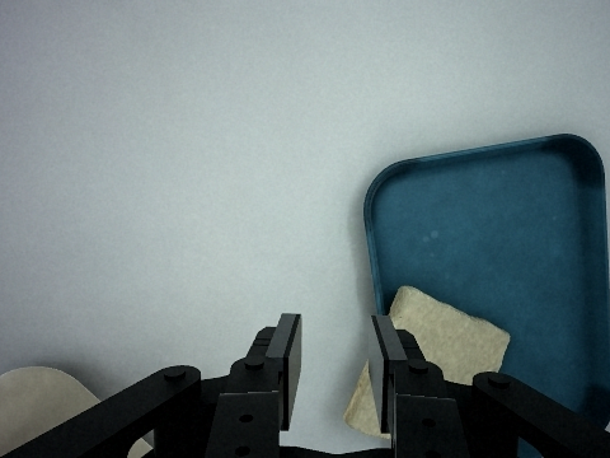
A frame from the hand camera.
Operator: What distance along the pointing axis separates the jaws from the point at x=460, y=260 in millimetres?
Robot: 154 millimetres
Operator: What is the current distance between the fingertips and the point at x=445, y=172 in millimetres?
Robot: 178 millimetres
Operator: gripper to the point at x=463, y=183 move?? left right up down fwd back
Report lengths in millimetres.
Robot: 87 millimetres right, then 48 millimetres up, then 155 millimetres forward
Operator: Sideways adjustment for the point at x=460, y=260 in millimetres?
Robot: 88 millimetres right
